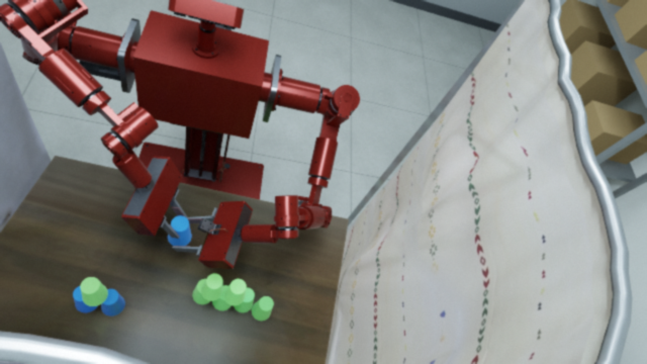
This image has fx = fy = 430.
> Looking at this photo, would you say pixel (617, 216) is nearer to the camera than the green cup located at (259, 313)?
Yes.
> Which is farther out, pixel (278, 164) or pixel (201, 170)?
pixel (278, 164)
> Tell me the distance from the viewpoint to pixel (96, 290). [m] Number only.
1.04
